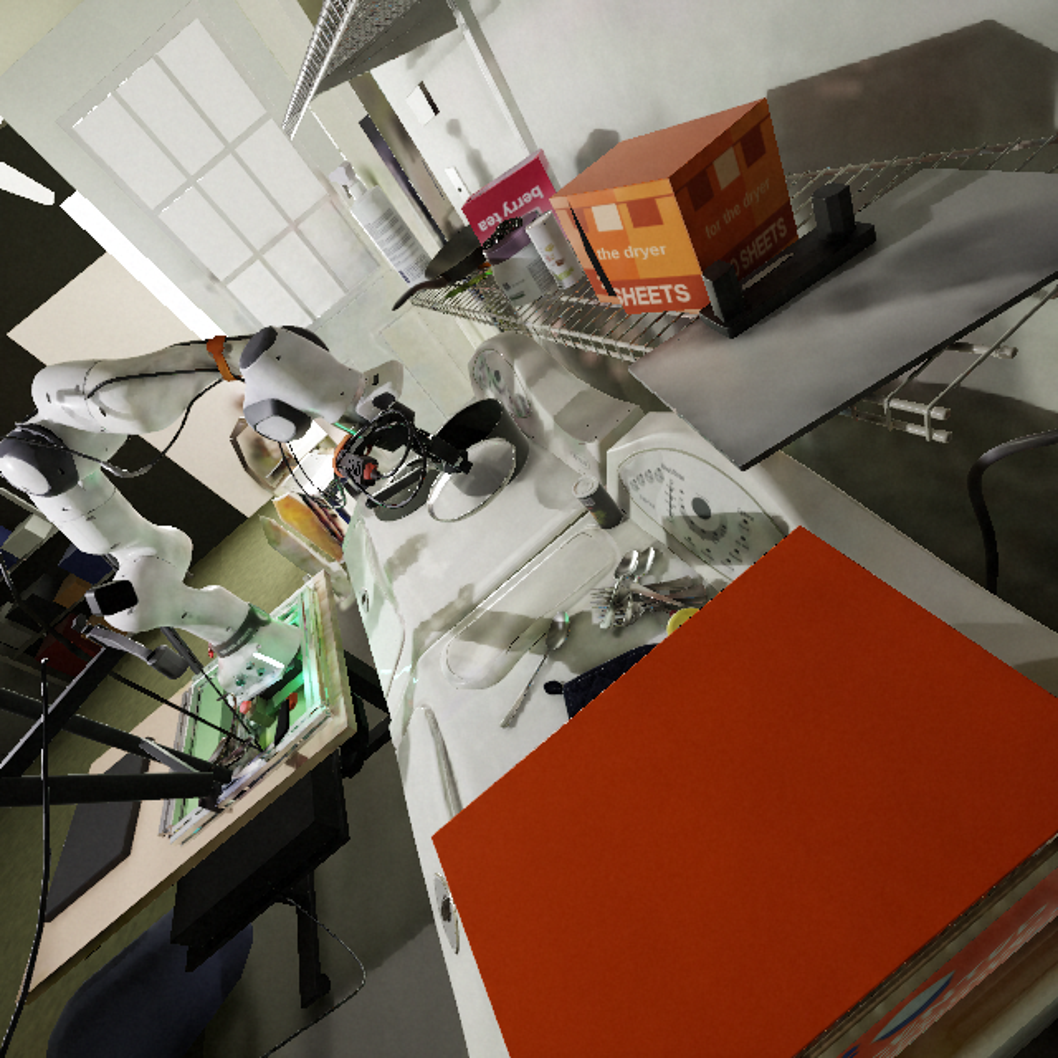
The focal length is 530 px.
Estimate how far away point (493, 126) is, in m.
1.087
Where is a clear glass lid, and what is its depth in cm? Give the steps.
Location: (455, 493)
Endpoints: (428, 514), (514, 445)
Span in pixels = √((514 − 428)² + (514 − 445)²) = 110 px
Actual span ≈ 19.1 cm
Distance from the camera = focal length × actual span / span in pixels = 530 × 19.1 / 110 = 92.0 cm
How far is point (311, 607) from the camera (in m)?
1.414
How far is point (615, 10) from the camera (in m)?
0.681
